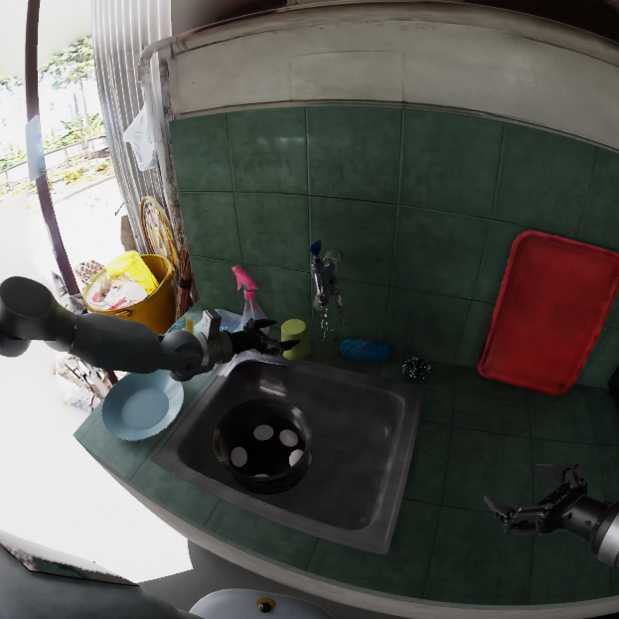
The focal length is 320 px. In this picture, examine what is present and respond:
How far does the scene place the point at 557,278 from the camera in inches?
22.46

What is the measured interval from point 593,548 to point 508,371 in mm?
613

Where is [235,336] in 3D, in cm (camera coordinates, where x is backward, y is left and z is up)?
(-73.0, 16.8, -6.2)

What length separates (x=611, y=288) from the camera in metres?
0.508

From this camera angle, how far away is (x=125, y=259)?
1298 mm

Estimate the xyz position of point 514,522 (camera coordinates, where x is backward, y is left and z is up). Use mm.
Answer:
(-271, -234, -255)

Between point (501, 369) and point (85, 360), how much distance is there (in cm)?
93.2

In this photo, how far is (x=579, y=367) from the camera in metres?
0.613

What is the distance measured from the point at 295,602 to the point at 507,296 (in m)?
1.135

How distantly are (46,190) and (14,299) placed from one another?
0.957 meters

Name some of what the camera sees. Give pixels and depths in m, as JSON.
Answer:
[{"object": "grey rag", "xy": [329, 255], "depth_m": 0.725}, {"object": "dark brown rod", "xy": [32, 88], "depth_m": 0.710}, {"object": "red tray", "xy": [558, 325], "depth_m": 0.615}]

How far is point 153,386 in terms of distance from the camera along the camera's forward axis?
2.596 feet

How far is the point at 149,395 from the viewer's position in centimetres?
76.7

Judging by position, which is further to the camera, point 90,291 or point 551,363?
point 90,291

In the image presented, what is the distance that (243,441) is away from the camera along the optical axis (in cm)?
81.6

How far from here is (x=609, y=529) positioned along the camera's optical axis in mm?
167

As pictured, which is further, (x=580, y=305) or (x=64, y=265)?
(x=64, y=265)

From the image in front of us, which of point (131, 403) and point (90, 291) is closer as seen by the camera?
point (131, 403)
